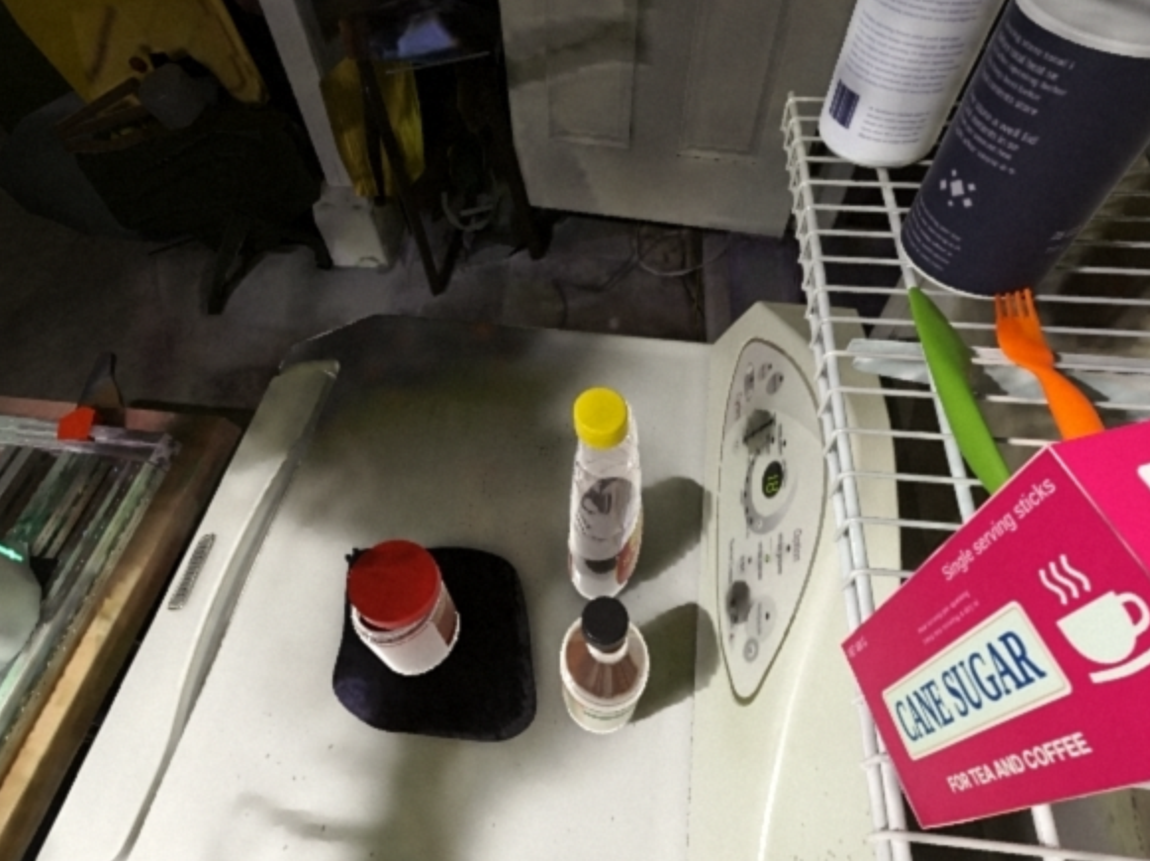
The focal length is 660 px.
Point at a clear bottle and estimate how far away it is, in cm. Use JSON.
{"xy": [598, 557], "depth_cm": 52.3}
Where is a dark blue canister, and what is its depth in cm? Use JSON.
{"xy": [1057, 90], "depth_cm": 28.1}
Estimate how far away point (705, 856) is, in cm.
47.2
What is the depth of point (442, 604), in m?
0.511
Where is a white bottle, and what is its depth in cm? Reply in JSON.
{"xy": [893, 76], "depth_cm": 39.1}
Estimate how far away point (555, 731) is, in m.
0.546
